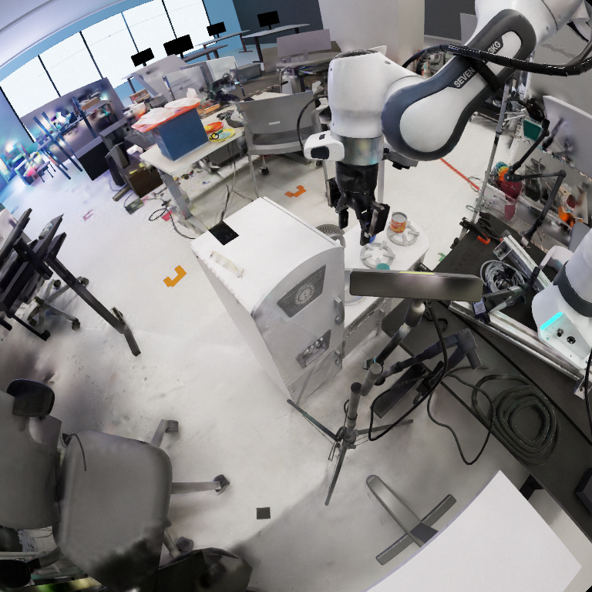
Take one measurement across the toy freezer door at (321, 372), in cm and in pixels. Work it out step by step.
Physical span ≈ 24.5 cm
Endpoints: (291, 397), (342, 356)
Span in pixels = √((342 − 291)² + (397 − 356)²) = 65 px
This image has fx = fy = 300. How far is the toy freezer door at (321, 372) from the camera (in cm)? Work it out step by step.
Depth = focal length × physical span / span in pixels = 300 × 24.5 / 65 = 113.1 cm
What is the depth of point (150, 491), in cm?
73.7
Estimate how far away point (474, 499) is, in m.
0.432
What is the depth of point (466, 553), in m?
0.362
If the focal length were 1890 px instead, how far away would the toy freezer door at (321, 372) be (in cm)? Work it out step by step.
Depth = focal length × physical span / span in pixels = 1890 × 24.5 / 65 = 712.4 cm
